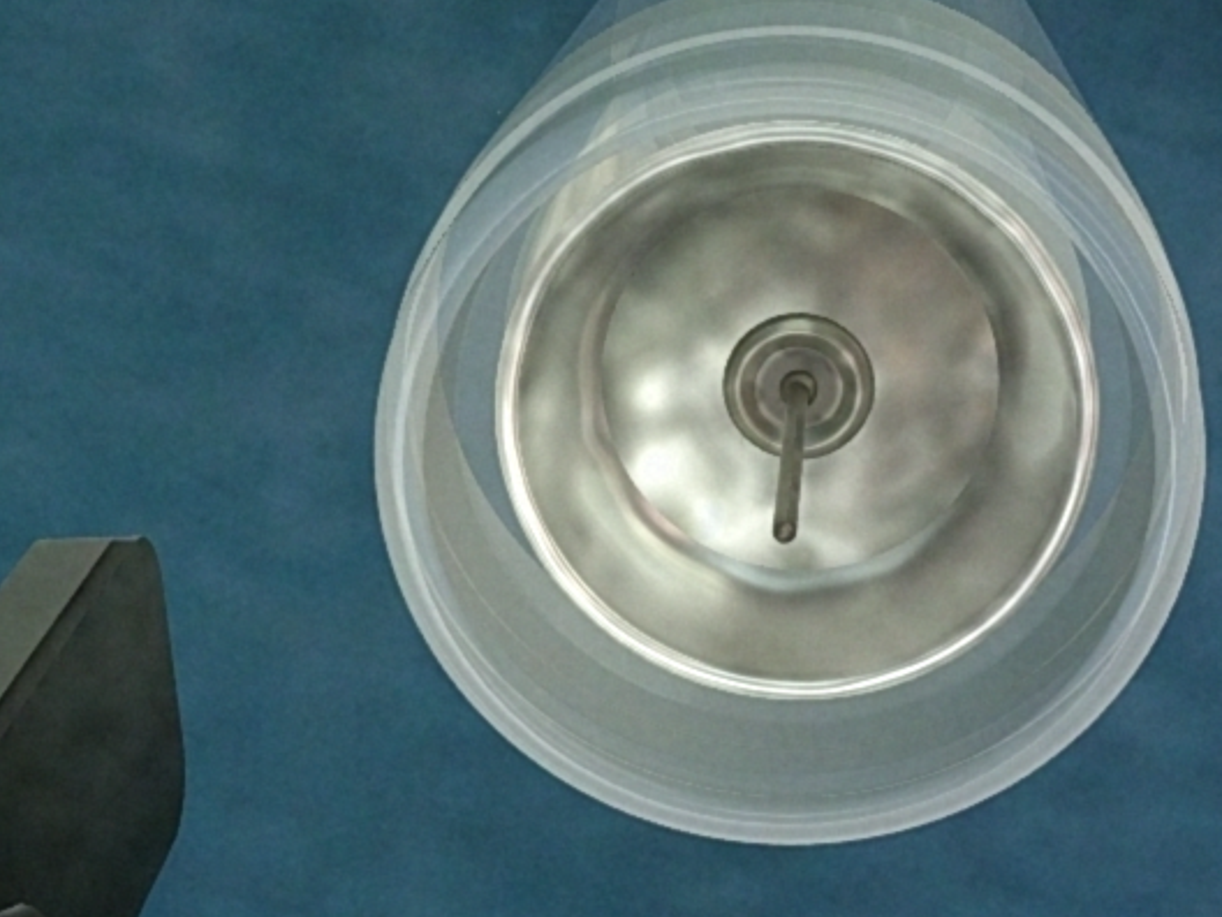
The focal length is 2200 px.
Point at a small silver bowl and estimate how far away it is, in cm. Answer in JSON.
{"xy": [857, 311], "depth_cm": 17.9}
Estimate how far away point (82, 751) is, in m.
0.130
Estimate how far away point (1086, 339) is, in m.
0.168
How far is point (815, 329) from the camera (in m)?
0.178
